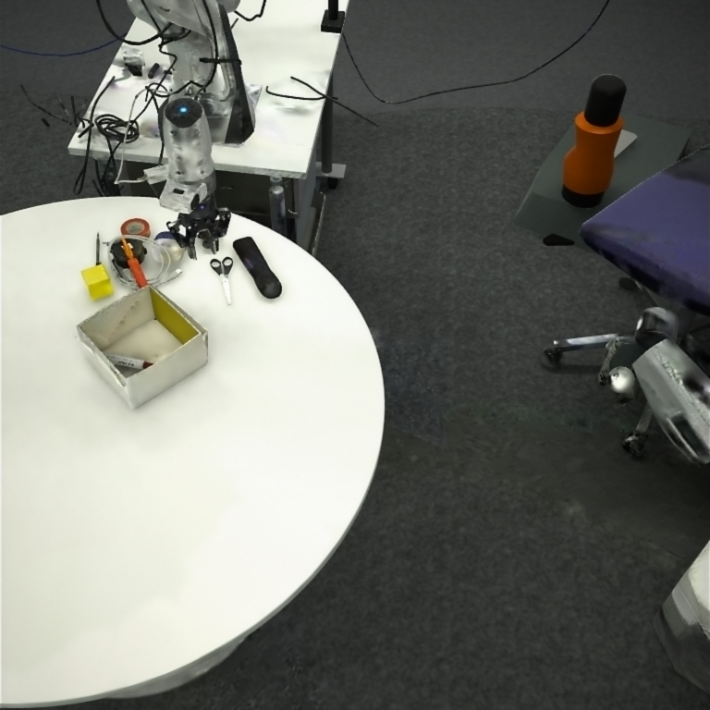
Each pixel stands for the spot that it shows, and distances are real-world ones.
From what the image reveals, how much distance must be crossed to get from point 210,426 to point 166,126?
56.8 cm

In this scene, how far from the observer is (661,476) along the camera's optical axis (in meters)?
2.499

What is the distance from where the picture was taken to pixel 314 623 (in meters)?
2.223

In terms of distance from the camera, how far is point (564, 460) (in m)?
2.528

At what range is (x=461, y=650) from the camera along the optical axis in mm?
2180

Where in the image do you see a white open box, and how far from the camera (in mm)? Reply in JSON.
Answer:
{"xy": [177, 355], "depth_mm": 1726}

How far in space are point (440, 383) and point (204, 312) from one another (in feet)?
3.270

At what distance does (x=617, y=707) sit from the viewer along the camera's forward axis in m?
2.096

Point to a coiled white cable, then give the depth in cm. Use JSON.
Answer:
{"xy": [119, 238], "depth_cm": 198.2}

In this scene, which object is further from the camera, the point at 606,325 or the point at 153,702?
the point at 606,325

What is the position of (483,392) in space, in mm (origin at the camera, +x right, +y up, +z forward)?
(386, -113, 2679)

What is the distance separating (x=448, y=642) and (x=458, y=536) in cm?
29.3

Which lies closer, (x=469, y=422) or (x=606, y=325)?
(x=469, y=422)

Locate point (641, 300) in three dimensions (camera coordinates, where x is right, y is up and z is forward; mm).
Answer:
(941, 178, 2923)

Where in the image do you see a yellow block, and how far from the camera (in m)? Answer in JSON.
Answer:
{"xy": [97, 288], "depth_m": 1.905}

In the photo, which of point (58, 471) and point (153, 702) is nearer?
point (58, 471)

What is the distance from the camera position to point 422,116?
3548mm

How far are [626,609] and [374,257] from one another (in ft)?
4.604

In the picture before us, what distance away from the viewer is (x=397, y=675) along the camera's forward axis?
2.141 metres

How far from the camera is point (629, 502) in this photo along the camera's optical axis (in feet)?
8.022
